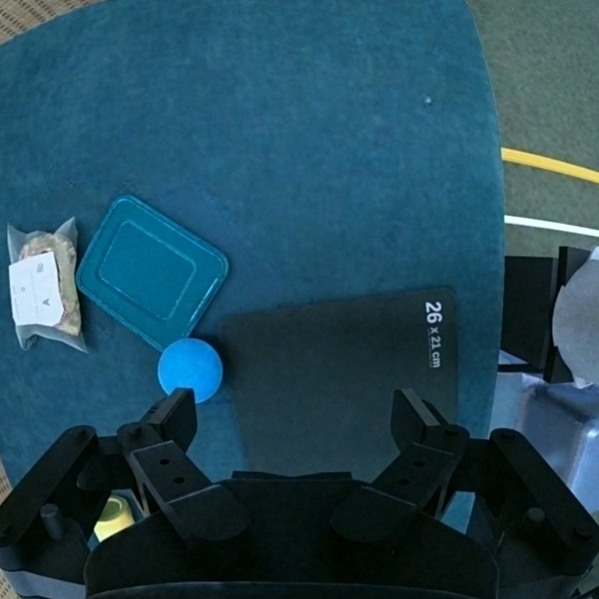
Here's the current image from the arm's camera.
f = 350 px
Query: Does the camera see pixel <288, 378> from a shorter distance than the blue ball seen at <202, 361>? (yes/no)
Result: no
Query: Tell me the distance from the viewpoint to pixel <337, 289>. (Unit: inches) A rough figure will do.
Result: 14in
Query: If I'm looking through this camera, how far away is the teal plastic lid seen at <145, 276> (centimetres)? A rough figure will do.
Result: 34cm
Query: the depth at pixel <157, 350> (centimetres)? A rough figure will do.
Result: 35cm
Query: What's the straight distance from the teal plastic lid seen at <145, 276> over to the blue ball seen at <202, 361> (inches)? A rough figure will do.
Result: 5in
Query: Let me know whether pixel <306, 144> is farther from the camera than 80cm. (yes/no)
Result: no
